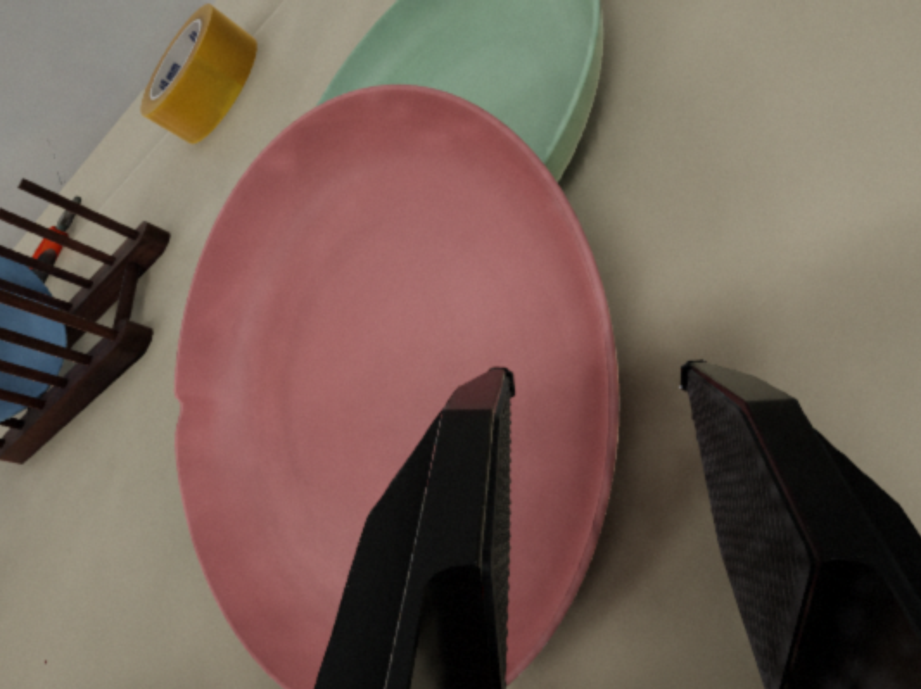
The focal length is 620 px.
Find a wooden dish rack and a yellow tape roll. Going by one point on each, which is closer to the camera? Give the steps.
Wooden dish rack: pixel (83, 382), depth: about 45.5 cm
Yellow tape roll: pixel (180, 104), depth: about 51.2 cm
Depths: 45.5 < 51.2
Closer: wooden dish rack
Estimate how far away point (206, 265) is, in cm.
24.3
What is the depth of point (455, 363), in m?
0.198
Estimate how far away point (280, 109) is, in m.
0.452
